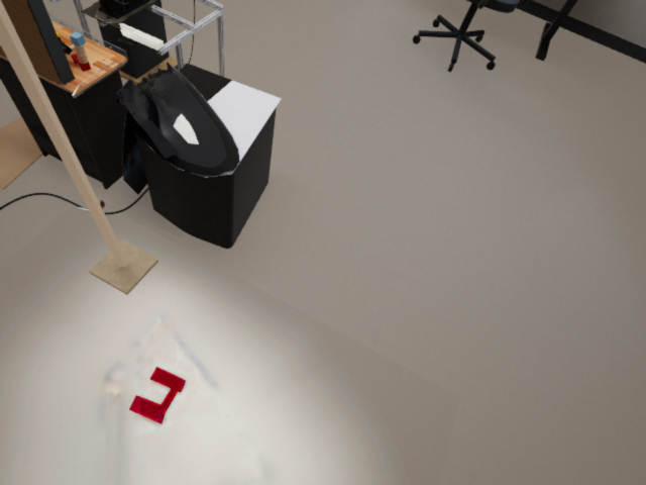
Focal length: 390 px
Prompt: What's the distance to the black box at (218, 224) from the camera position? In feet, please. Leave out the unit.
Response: 5.2

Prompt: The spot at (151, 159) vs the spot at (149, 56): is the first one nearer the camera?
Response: yes

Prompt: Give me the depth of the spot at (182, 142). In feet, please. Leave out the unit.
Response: 4.3

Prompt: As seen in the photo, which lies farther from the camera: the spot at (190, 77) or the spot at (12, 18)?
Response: spot at (190, 77)

